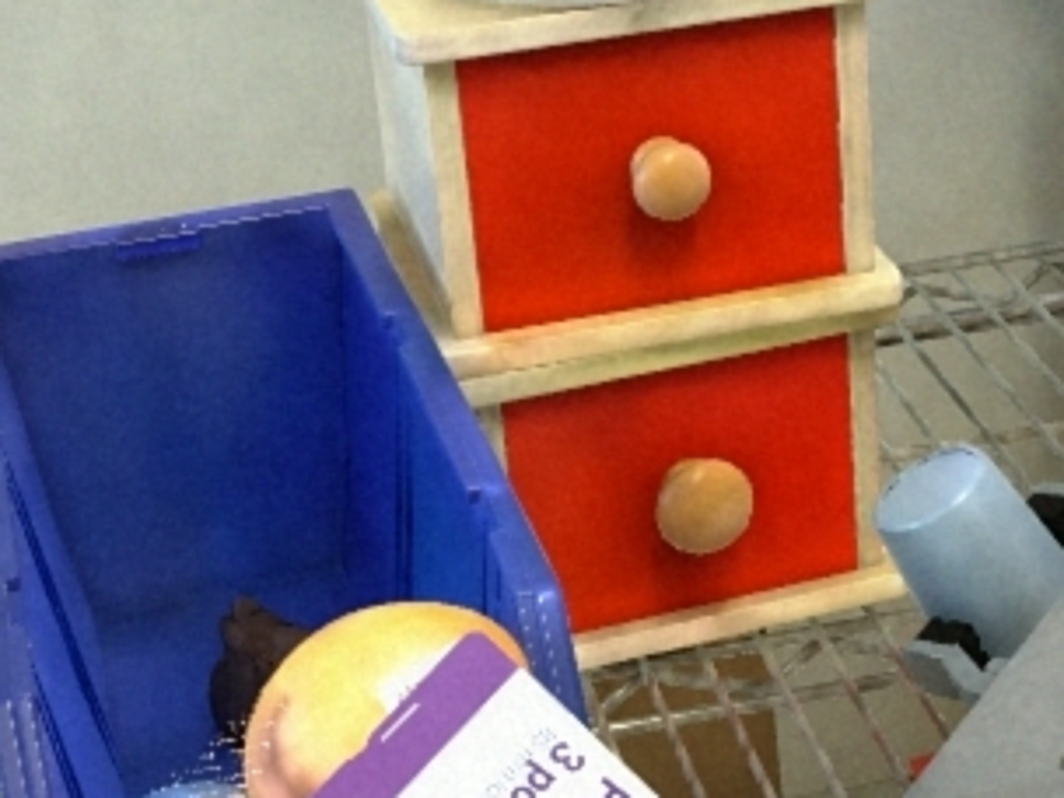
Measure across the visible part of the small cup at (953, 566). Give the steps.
Physical span ≈ 4.2 cm
Endpoints: (913, 599), (1028, 507)
Span in pixels = √((1028 - 913)² + (599 - 507)²) = 147 px
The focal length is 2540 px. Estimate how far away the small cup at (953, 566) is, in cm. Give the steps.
Distance = focal length × physical span / span in pixels = 2540 × 4.2 / 147 = 72.6 cm
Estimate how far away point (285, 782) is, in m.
0.565
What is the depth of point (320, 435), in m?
0.875
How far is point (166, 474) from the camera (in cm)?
86.6
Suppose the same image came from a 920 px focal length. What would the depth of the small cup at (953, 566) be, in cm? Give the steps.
Distance = focal length × physical span / span in pixels = 920 × 4.2 / 147 = 26.3 cm
